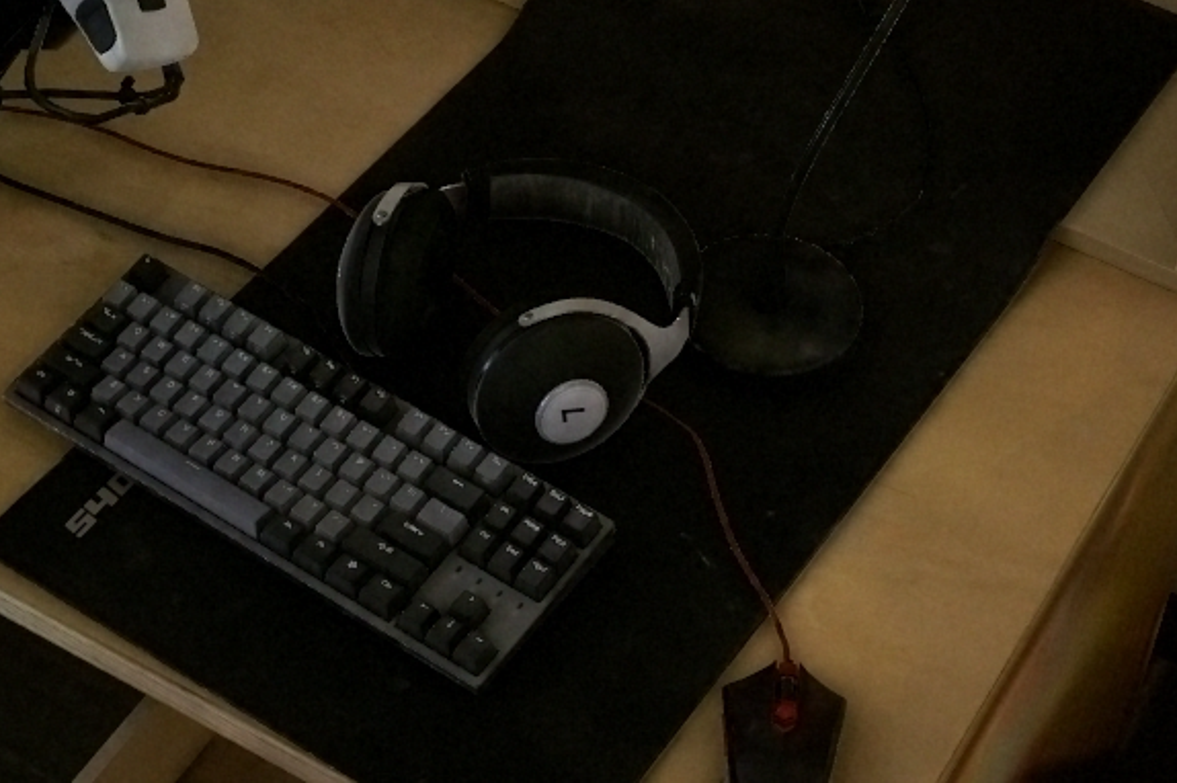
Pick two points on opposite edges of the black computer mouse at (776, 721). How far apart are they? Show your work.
Real size ≈ 6.7 cm
Opposite edges: (722, 721), (844, 721)
Size in the image = 844 − 722 = 122 px
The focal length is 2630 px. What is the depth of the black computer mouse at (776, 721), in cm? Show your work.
Depth = focal length × real size / size in the image = 2630 × 6.7 / 122 = 144.4 cm
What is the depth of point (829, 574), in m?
1.52
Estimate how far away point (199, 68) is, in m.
1.79
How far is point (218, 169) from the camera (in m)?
1.72
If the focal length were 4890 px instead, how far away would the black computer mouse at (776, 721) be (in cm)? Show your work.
Depth = focal length × real size / size in the image = 4890 × 6.7 / 122 = 268.5 cm
